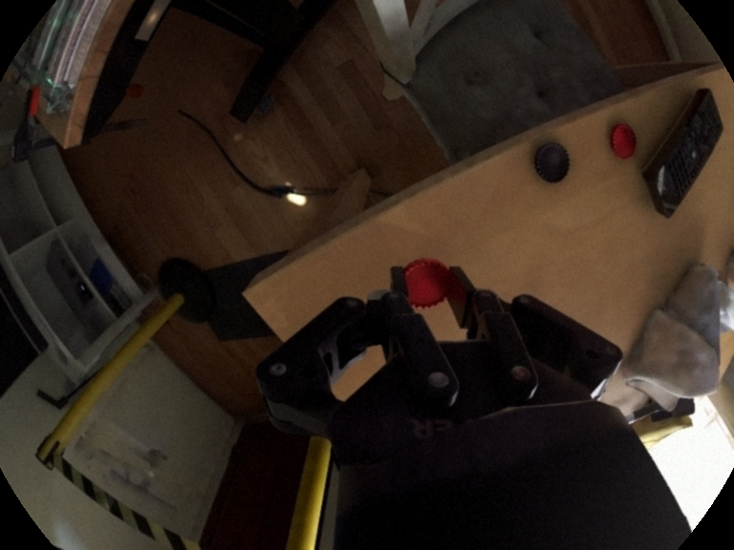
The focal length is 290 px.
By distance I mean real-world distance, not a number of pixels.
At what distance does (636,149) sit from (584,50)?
34.4 cm

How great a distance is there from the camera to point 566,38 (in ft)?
0.935

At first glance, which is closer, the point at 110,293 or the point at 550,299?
the point at 550,299

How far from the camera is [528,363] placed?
7.4 centimetres

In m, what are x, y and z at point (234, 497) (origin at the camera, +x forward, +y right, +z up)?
(1.122, -0.733, -1.236)

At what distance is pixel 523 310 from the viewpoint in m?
0.112

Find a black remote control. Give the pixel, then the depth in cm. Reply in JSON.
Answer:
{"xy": [664, 175], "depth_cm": 14.1}

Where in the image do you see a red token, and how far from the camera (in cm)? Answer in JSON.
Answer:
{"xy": [622, 141], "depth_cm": 15.5}

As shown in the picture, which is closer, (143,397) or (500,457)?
(500,457)

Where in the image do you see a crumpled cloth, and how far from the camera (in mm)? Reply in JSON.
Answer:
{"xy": [675, 345], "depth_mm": 191}

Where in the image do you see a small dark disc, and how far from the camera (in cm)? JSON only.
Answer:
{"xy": [550, 159], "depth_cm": 17.5}

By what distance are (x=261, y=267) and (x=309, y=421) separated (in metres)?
1.104

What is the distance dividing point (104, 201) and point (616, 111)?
1.780 metres

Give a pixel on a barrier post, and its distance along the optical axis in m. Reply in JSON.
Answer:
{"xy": [184, 298], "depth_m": 1.131}

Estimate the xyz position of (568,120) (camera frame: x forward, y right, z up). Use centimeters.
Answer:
(16.9, 16.5, 12.6)

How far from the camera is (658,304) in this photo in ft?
0.755

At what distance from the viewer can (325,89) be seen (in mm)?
774

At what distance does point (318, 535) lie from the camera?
0.794 m

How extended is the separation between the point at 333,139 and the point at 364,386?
3.003 feet

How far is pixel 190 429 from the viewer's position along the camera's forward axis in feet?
4.473

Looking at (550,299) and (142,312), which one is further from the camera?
(142,312)

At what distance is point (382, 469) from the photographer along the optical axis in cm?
4.1
